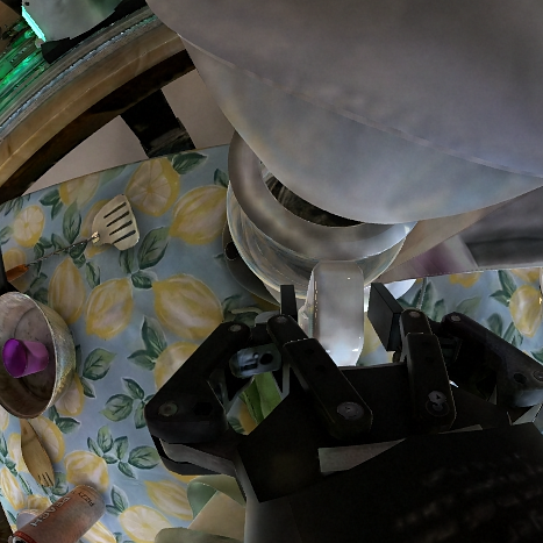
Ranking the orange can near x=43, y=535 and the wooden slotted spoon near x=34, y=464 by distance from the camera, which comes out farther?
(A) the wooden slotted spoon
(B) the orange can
A
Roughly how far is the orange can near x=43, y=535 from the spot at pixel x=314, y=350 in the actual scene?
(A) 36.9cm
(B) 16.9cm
A
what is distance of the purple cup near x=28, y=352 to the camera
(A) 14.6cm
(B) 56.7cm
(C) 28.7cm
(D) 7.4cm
C
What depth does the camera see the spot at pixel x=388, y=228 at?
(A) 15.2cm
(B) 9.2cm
A
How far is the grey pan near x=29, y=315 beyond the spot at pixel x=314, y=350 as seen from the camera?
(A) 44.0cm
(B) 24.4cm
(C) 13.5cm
B
